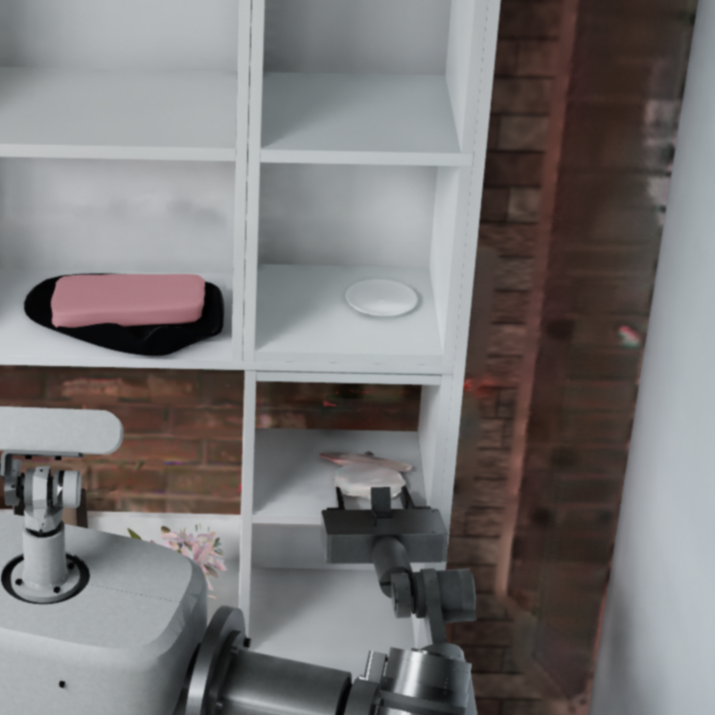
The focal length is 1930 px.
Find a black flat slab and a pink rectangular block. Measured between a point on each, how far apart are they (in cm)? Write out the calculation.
Black flat slab: pixel (190, 332), depth ≈ 263.9 cm
Pink rectangular block: pixel (134, 301), depth ≈ 269.1 cm
Difference across the image ≈ 8.9 cm
Depth difference = 269.1 - 263.9 = 5.2 cm
Straight-line distance = sqrt(difference across the image^2 + depth difference^2) = sqrt(8.9^2 + 5.2^2) = 10.3 cm
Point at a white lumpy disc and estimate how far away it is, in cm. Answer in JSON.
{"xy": [358, 474], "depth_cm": 283.5}
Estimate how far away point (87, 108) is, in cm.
256.5
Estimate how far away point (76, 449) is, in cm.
191.7
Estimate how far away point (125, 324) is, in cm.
268.8
